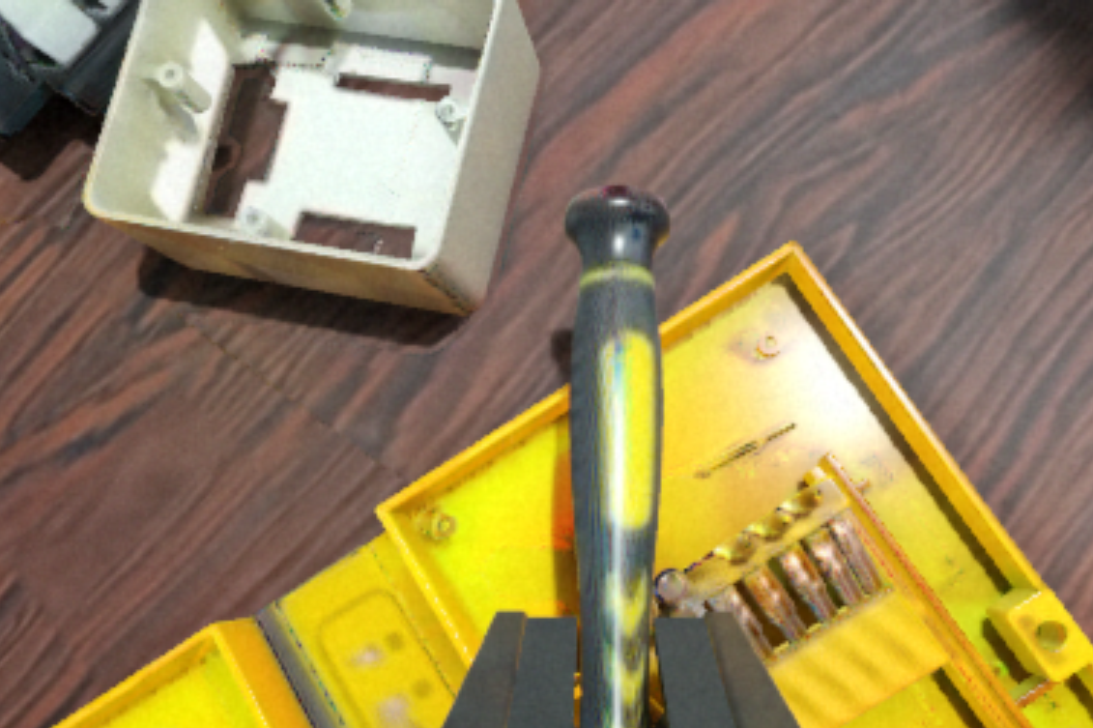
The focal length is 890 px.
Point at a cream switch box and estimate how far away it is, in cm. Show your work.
Position in the image: (445, 175)
Edges: (113, 92), (518, 163)
Span in pixels = sqrt((518 - 113)^2 + (163 - 92)^2) = 411 px
True span: about 8.7 cm
Depth = focal length * true span / span in pixels = 890 * 8.7 / 411 = 18.8 cm
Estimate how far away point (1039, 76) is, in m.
0.197
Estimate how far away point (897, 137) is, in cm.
19.9
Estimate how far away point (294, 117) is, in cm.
21.6
